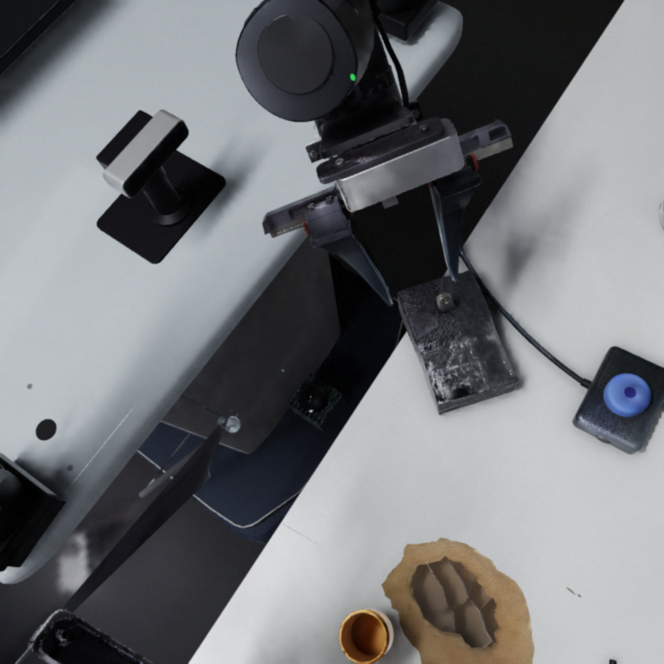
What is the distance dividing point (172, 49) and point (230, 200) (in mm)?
215

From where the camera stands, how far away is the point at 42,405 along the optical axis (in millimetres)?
575

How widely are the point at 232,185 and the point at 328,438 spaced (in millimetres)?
632

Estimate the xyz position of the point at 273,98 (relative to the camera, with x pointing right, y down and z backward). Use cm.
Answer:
(-3.0, -12.0, -33.9)

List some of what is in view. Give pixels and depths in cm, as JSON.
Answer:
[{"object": "black usb cable", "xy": [500, 307], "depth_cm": 55.8}, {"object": "black rectangular block", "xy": [481, 371], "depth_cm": 51.5}, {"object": "copper coloured cylinder", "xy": [373, 629], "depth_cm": 48.1}]

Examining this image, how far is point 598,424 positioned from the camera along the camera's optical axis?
0.50 metres

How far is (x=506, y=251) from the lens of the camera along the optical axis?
0.59 m

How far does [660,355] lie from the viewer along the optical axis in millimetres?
531

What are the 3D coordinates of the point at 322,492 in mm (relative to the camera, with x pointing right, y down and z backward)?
(-8, 129, -527)

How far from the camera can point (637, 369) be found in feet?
1.67

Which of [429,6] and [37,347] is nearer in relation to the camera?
[37,347]

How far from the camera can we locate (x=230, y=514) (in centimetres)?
114.0

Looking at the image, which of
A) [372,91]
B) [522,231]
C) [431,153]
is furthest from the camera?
[522,231]

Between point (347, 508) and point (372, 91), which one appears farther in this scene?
point (347, 508)

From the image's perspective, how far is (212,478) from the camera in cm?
116.9

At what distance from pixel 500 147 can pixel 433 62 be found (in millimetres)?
292

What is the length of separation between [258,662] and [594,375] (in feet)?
1.12

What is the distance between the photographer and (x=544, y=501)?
0.50 m
